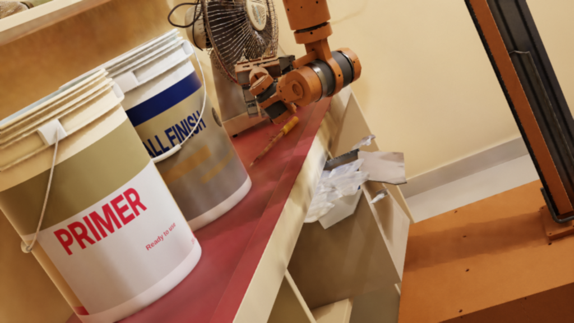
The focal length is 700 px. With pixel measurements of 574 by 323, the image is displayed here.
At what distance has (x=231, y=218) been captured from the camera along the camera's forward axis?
1.494 metres

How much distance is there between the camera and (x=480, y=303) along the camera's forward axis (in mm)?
1682

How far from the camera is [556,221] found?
174.2cm

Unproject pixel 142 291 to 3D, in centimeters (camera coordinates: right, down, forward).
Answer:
(-26.1, 23.4, 125.9)

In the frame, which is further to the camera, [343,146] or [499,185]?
[499,185]

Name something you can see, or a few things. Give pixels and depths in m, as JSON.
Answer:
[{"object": "long yellow handled screwdriver", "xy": [291, 121], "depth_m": 1.961}, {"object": "white paint bucket", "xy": [96, 209], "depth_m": 1.212}]

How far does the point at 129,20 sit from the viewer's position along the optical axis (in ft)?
6.918

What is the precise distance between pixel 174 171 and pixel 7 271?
38.4 cm

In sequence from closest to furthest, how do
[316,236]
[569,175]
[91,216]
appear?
[91,216] < [316,236] < [569,175]

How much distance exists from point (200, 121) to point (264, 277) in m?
0.472

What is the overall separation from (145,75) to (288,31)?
5.631 feet

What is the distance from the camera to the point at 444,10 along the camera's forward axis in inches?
114.96

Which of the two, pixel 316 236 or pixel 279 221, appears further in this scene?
pixel 316 236

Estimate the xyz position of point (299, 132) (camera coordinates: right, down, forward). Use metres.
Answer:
(0.033, -0.079, 1.887)

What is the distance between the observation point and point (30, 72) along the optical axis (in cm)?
159.8

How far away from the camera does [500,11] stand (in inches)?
64.65

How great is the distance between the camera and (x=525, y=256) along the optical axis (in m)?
1.771

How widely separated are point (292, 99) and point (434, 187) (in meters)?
1.974
